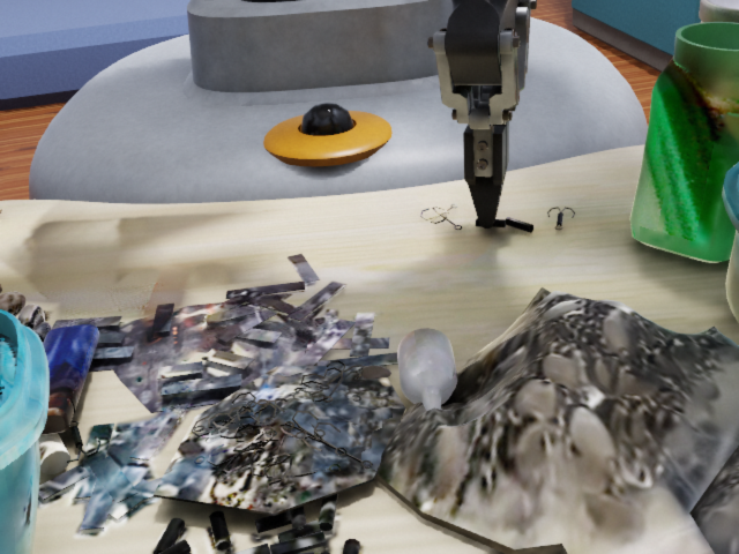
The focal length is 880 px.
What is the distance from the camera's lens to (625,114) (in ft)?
2.342

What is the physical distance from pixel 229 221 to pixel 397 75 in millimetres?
253

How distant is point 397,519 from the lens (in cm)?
30.4

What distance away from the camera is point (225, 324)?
419 millimetres

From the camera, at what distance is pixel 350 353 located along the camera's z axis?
0.394 meters

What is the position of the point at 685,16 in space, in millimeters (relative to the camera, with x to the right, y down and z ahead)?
(528, -435, 1473)

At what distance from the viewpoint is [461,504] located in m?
0.297

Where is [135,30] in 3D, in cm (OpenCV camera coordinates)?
(-45.5, -48.0, 171.6)

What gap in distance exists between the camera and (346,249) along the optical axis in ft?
1.598

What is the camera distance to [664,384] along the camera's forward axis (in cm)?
31.7

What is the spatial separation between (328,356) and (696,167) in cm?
19.6

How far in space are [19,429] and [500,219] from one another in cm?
30.5

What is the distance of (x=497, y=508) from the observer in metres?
0.291

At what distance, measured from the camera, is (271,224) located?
524 mm

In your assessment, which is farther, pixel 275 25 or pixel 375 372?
pixel 275 25

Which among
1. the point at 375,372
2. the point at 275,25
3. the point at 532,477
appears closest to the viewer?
the point at 532,477

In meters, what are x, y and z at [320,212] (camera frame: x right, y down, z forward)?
(-0.030, -0.039, 0.533)

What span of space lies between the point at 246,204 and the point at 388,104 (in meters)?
0.198

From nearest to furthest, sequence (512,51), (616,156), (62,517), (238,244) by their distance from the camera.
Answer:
1. (62,517)
2. (512,51)
3. (238,244)
4. (616,156)

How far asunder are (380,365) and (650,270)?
0.153 m

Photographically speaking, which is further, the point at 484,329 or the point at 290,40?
the point at 290,40

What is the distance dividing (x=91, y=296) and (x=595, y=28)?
5.263 feet

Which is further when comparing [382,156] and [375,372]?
[382,156]
